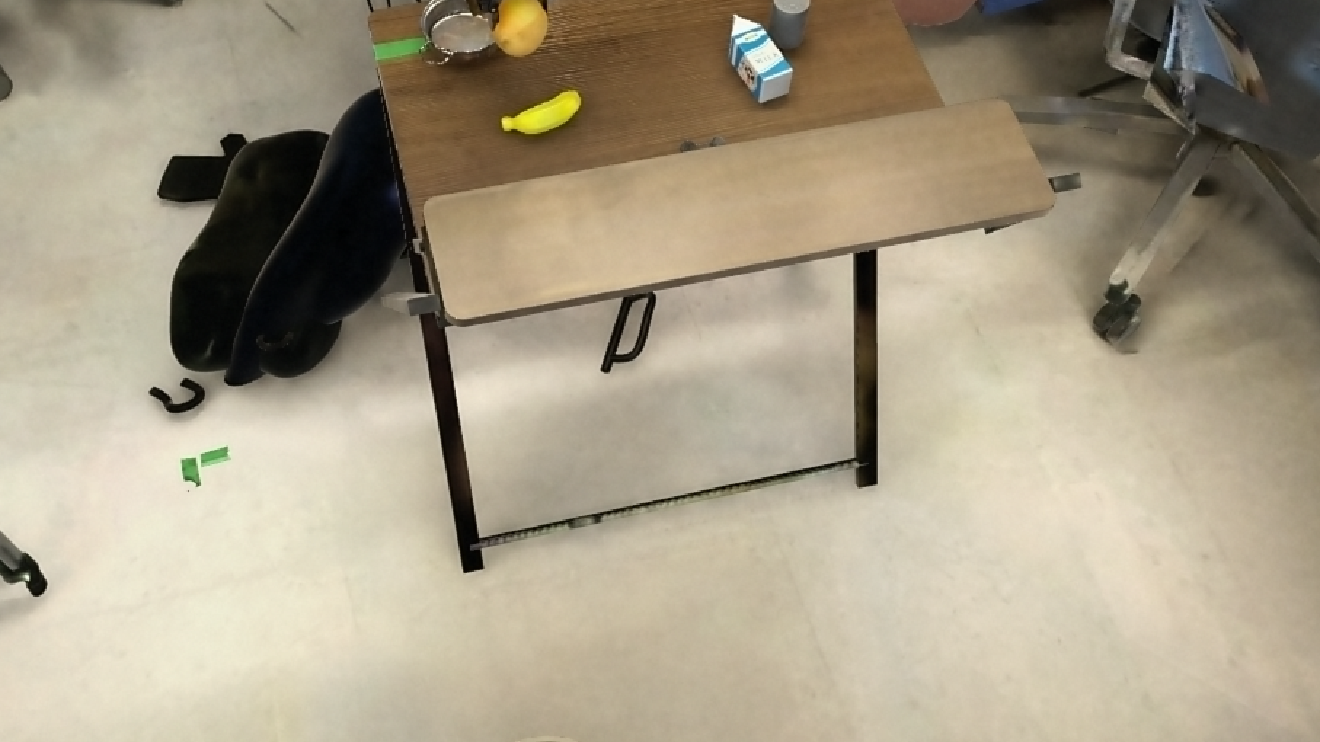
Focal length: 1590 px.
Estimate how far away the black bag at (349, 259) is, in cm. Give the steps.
Real size ≈ 16.5 cm
Endpoints: (288, 228), (387, 279)
Apparent size = √((387 - 288)² + (279 - 228)²) = 111 px
Distance from the camera = focal length · real size / apparent size = 1590 · 16.5 / 111 = 236.4 cm
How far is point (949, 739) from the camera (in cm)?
213.8
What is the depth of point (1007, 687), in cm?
218.2
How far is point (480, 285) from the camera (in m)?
1.530
